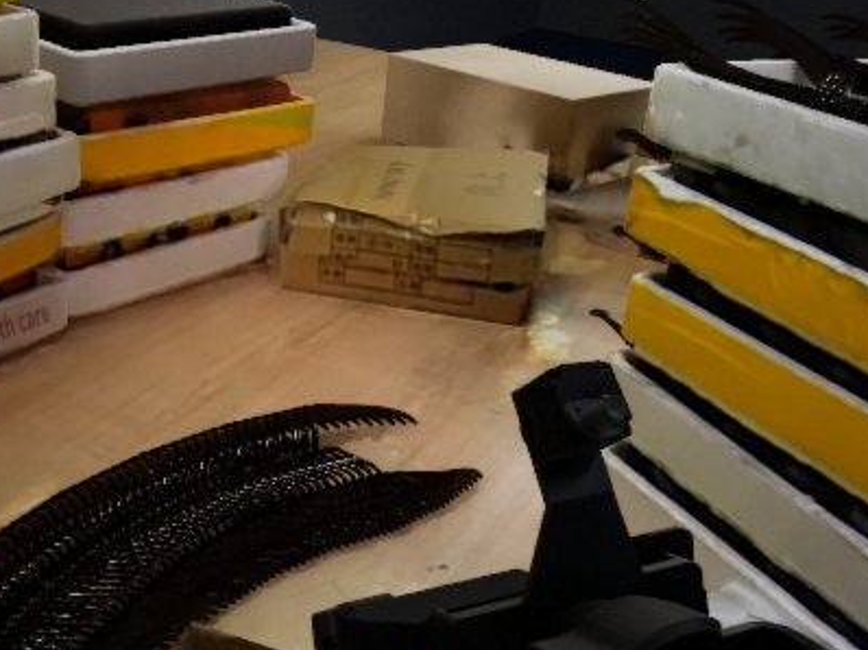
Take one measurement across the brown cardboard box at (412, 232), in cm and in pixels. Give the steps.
Real span ≈ 33.1 cm
Opposite edges: (279, 225), (542, 239)
Span in the image = sqrt((542 - 279)^2 + (239 - 225)^2) = 263 px
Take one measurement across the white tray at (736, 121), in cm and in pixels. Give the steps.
Real span ≈ 5.5 cm
Opposite edges: (773, 184), (802, 106)
Span in the image = sqrt((802 - 773)^2 + (184 - 106)^2) = 83 px
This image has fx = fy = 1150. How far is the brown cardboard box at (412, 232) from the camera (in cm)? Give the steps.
Distance = focal length * real span / span in the image = 1150 * 33.1 / 263 = 144.7 cm
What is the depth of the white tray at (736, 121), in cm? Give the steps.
Distance = focal length * real span / span in the image = 1150 * 5.5 / 83 = 76.2 cm
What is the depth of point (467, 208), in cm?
148.6
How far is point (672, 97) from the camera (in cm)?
86.1
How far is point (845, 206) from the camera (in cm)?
75.6
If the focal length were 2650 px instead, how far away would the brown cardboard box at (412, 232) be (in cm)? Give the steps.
Distance = focal length * real span / span in the image = 2650 * 33.1 / 263 = 333.5 cm
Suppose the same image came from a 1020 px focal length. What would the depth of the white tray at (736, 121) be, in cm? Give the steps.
Distance = focal length * real span / span in the image = 1020 * 5.5 / 83 = 67.6 cm
